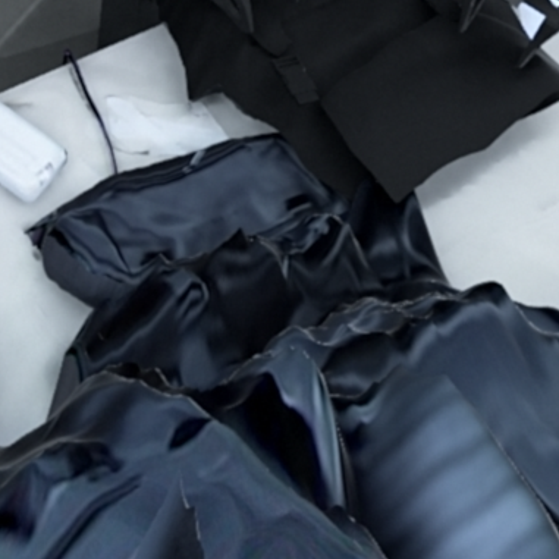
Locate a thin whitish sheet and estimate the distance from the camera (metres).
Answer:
(141, 129), 1.379 metres

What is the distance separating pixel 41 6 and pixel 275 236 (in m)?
0.788

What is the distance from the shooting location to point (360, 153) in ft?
4.263

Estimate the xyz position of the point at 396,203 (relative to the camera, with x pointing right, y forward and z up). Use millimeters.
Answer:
(120, 1310, 79)

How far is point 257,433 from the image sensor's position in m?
0.907

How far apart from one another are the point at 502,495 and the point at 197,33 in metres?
0.695

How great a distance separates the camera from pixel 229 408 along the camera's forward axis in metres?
0.927

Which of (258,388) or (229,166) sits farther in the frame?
(229,166)

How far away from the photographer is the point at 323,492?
0.882 metres

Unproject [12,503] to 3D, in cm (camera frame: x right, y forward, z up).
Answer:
(-18.8, 88.8, -15.8)

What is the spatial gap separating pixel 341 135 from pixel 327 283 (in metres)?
0.188

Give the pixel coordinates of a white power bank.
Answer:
[16, 162]

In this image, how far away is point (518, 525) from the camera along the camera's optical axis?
87.8 centimetres

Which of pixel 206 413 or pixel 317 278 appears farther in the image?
pixel 317 278

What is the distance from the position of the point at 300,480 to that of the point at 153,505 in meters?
0.102

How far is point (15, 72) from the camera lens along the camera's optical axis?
1.937 meters

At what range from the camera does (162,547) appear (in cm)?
77.3

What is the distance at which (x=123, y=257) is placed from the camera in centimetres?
122.4
